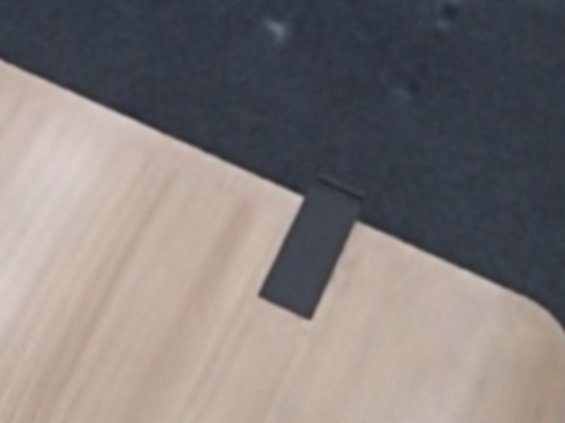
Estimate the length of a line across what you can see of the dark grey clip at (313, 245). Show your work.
True size: about 2.1 cm
Opposite edges: (286, 233), (339, 257)
Size in pixels = sqrt((339 - 286)^2 + (257 - 233)^2) = 58 px
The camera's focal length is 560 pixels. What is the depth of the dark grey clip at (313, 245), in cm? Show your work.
Depth = focal length * true size / size in pixels = 560 * 2.1 / 58 = 20.3 cm
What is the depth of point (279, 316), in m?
0.20
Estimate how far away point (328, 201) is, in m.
0.21
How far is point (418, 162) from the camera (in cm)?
84.7
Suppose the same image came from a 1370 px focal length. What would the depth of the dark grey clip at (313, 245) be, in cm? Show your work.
Depth = focal length * true size / size in pixels = 1370 * 2.1 / 58 = 49.6 cm
